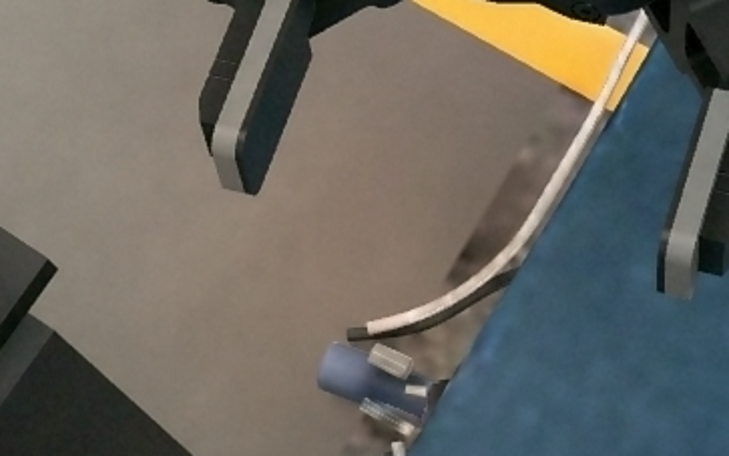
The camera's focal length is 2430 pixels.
Prompt: how far between pixel (681, 177) and pixel (298, 33)
[A] 0.151 meters
[B] 0.446 meters
[C] 0.260 meters
[D] 0.088 meters
Response: [D]

Prompt: how far between pixel (256, 151) and pixel (651, 346)
[A] 0.197 meters
[B] 0.022 meters
[C] 0.095 meters
[D] 0.046 meters
Response: [A]

Prompt: how far between pixel (555, 225) and pixel (489, 452)
[A] 0.136 meters
[B] 0.066 meters
Response: [B]

Prompt: What distance separates pixel (681, 177) from the camera?
[A] 0.471 meters
[B] 0.824 meters
Response: [A]

Prompt: Is pixel (298, 33) further back in the scene than pixel (489, 452)?
[A] No
[B] Yes
Response: [A]

